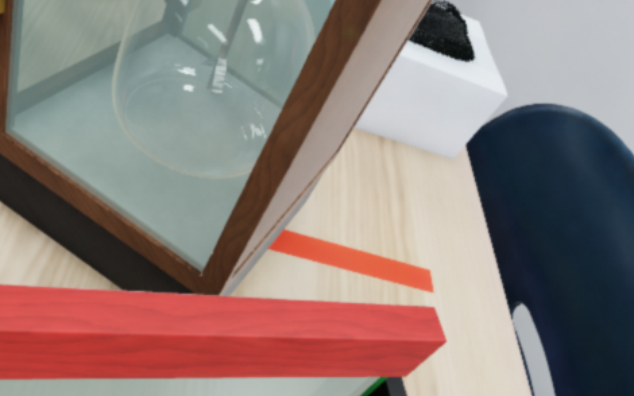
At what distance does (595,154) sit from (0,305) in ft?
1.68

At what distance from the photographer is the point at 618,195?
497 mm

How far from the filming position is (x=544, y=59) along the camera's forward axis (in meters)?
1.03

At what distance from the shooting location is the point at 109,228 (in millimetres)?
284

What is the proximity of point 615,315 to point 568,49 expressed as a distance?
666mm

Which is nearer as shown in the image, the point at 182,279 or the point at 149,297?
the point at 149,297

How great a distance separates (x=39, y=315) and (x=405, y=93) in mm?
397

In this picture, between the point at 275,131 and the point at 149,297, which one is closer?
the point at 149,297

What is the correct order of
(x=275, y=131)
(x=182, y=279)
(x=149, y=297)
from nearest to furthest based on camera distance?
(x=149, y=297) < (x=275, y=131) < (x=182, y=279)

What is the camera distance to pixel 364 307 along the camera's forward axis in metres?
0.15

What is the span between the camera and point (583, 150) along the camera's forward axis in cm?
53.1

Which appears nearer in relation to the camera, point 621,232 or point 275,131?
point 275,131

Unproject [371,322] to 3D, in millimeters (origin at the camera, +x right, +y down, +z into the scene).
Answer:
(14, 31, 150)

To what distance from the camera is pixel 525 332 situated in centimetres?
119.9

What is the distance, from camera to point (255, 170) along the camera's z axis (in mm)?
225

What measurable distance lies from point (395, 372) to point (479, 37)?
432mm

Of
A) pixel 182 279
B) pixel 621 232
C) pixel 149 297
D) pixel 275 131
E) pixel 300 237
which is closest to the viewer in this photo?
pixel 149 297

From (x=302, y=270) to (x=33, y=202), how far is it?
16.1 centimetres

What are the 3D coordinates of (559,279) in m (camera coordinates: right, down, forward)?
(0.201, 0.068, 0.501)

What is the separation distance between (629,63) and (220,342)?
38.74 inches

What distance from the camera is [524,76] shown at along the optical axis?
1064 millimetres

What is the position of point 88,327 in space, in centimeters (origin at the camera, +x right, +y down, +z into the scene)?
(-4.6, 2.6, 11.9)

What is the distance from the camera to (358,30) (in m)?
0.18
